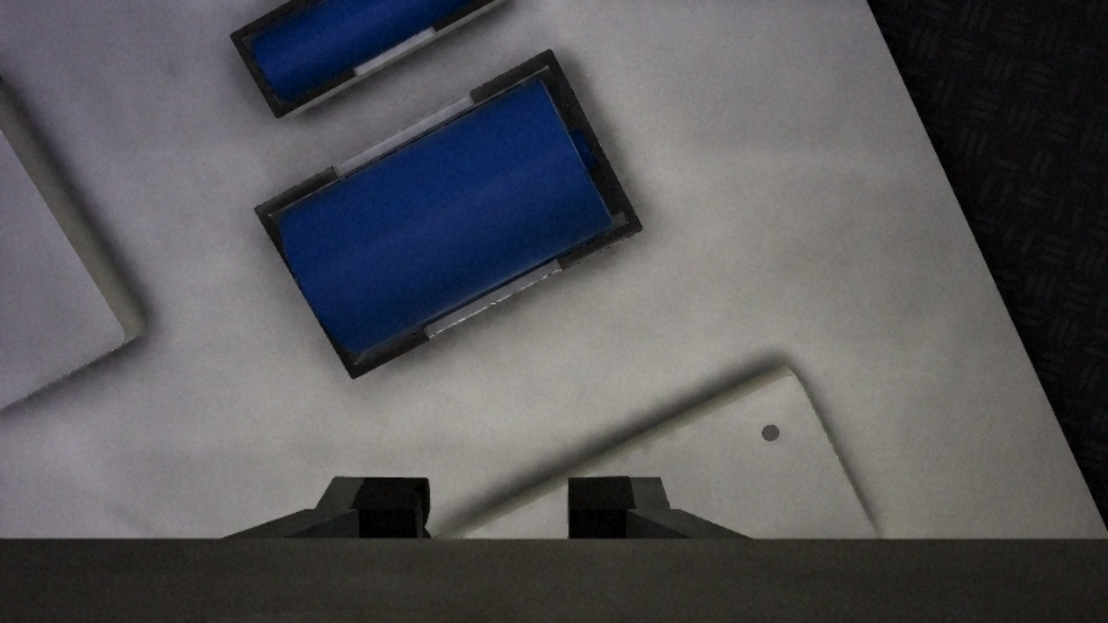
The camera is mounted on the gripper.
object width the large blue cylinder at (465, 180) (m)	0.03
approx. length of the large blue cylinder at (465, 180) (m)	0.06
